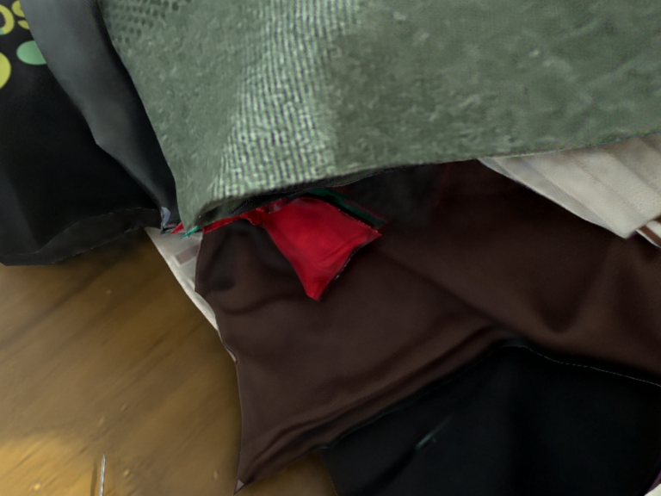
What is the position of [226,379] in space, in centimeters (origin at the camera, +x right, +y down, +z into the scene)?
(-5.4, 6.9, 25.1)

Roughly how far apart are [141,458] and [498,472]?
160 mm

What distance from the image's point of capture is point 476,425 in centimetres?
19.0

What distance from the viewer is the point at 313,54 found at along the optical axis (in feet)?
0.433

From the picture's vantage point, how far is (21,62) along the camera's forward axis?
0.566 ft

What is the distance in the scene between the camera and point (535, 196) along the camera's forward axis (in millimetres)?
172

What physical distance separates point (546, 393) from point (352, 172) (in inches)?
4.34

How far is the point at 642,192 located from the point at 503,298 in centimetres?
5.4

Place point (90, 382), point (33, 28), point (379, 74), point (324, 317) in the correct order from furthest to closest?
point (90, 382) > point (324, 317) > point (33, 28) > point (379, 74)

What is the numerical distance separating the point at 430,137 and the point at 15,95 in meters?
0.145

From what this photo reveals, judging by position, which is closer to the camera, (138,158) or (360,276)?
(138,158)

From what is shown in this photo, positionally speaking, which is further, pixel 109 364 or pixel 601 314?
pixel 109 364

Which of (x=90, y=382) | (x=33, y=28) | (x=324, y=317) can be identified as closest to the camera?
(x=33, y=28)

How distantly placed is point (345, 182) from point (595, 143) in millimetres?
66

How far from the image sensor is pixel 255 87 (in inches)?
5.51

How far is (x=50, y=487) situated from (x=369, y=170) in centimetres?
20.6

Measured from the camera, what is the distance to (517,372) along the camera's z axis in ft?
0.609

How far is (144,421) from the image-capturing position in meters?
0.237

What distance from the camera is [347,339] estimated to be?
21.9 centimetres

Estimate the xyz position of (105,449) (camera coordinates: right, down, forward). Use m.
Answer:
(-0.108, 0.096, 0.229)

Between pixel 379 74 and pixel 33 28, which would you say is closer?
pixel 379 74

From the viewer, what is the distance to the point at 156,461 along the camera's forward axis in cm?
22.6

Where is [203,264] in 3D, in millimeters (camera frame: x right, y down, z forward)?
(-73, 10, 277)
